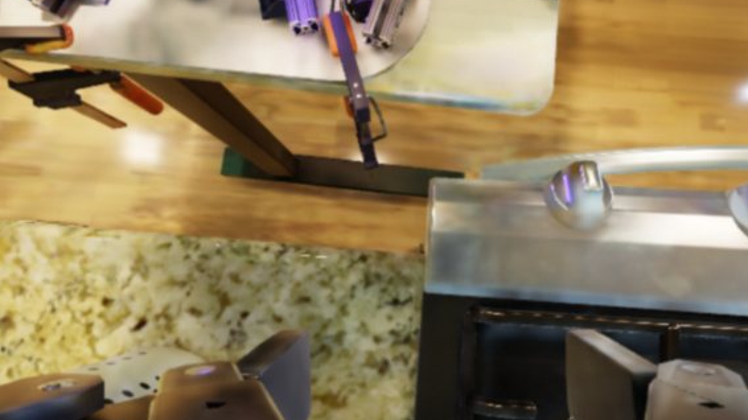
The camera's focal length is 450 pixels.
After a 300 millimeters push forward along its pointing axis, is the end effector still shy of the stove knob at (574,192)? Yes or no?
No
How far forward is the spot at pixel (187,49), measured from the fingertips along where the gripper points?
Approximately 265 millimeters
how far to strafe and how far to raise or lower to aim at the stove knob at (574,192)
103 millimeters right, 64 millimeters up
